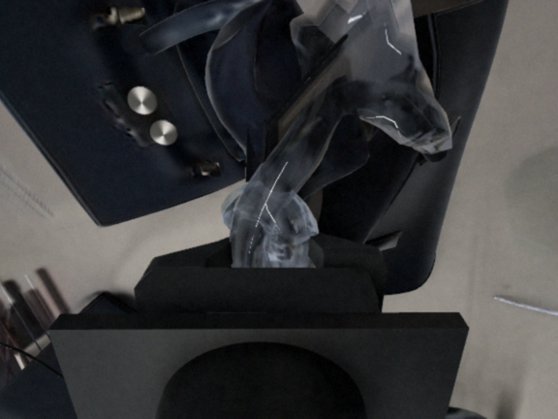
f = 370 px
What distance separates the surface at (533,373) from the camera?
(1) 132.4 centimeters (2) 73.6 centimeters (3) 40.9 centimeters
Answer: 3
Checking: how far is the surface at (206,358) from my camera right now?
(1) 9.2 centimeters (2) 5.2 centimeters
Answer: 1
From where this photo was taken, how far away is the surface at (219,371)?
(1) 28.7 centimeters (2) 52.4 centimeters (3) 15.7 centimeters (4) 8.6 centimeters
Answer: 4
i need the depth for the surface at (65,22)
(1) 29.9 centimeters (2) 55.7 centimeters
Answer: 1
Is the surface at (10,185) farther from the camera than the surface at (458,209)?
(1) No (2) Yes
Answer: 2
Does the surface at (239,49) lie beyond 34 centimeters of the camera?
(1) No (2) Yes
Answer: 1
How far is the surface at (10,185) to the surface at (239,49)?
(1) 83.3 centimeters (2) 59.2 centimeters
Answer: 2
